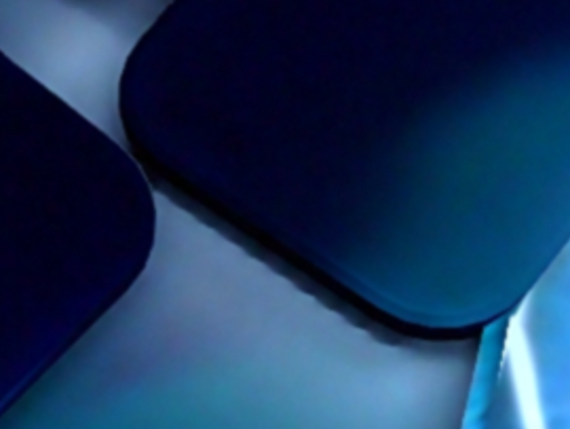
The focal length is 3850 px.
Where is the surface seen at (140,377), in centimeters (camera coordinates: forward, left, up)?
(50.4, 1.9, -2.1)

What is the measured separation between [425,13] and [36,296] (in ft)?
0.221

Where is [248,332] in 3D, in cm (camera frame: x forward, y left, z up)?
(50.7, 0.5, -1.6)

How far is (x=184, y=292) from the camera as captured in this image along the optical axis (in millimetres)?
510

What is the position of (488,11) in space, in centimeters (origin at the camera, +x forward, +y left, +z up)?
(52.5, -2.8, 2.8)

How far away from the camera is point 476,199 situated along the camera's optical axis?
1.677 ft

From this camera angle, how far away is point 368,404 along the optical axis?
1.649 ft

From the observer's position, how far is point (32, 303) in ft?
1.652

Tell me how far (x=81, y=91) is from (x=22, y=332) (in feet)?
0.130

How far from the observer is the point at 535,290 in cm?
50.6

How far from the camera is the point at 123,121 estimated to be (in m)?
0.518

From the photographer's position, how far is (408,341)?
507 mm

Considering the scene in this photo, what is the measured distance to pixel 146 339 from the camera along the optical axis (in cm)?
50.7

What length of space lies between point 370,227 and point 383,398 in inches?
0.91

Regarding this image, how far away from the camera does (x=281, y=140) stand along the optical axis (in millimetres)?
515

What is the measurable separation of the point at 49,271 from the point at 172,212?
0.020 m
